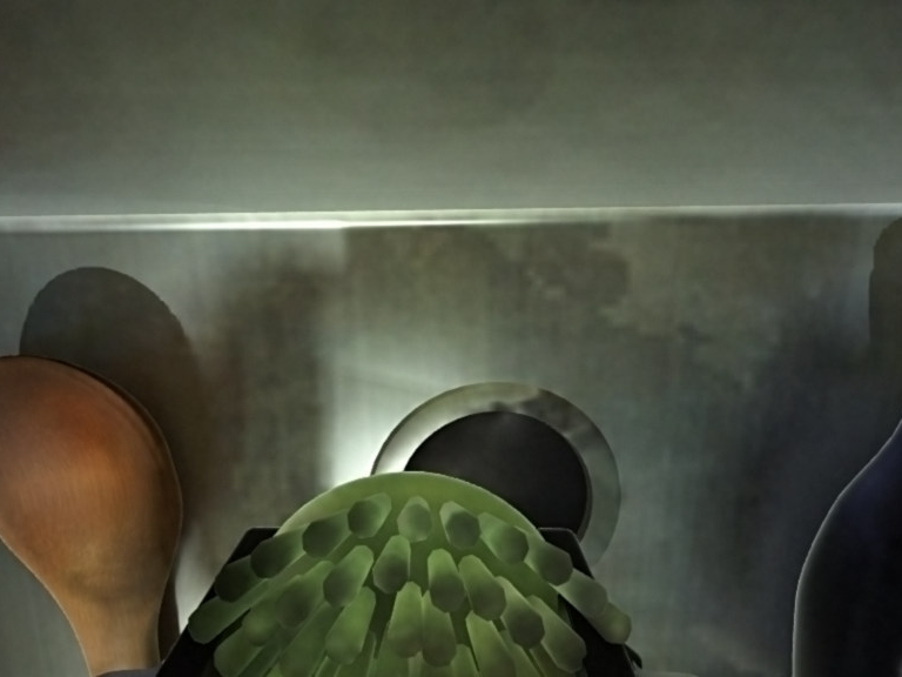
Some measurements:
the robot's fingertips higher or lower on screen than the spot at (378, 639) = higher
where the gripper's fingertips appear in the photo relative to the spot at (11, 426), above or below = below
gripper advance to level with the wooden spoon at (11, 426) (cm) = 5.8
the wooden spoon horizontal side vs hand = left
